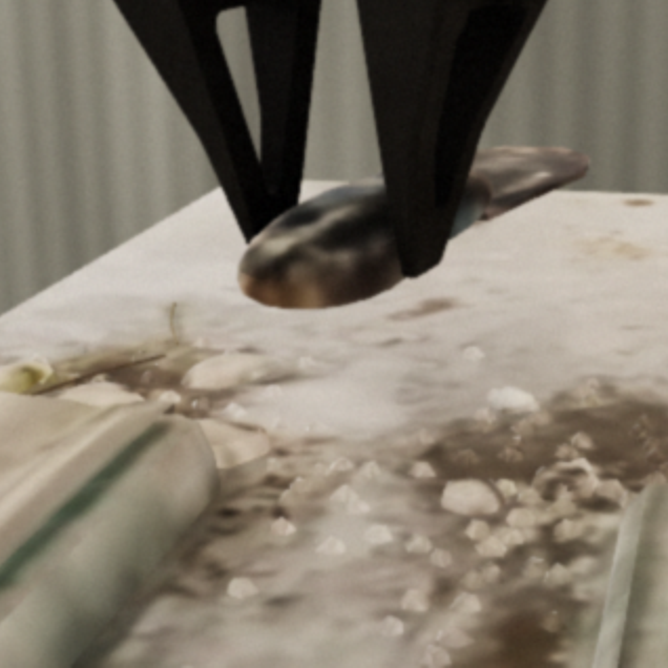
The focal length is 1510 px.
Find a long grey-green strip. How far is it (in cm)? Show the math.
Location: (57, 568)
Edges: (35, 533), (113, 616)
Apparent size = √((113 − 35)² + (616 − 533)²) = 114 px
Real size ≈ 2.4 cm
Depth = focal length × real size / apparent size = 1510 × 2.4 / 114 = 31.8 cm
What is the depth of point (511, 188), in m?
0.430
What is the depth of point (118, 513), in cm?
32.4
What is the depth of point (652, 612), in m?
0.282
